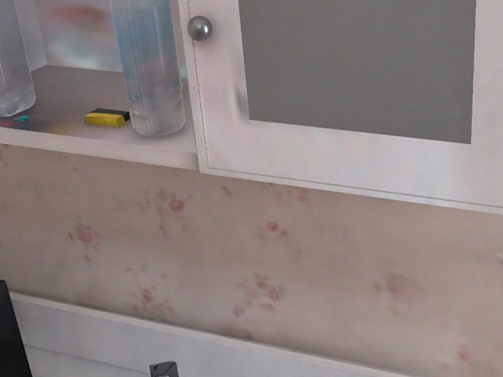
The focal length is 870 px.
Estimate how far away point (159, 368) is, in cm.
90.9
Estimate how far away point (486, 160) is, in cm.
78.4
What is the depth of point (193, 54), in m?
0.847
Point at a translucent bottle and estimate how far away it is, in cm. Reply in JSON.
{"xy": [145, 18], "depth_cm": 90.3}
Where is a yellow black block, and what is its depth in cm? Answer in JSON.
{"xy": [96, 114], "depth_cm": 101.5}
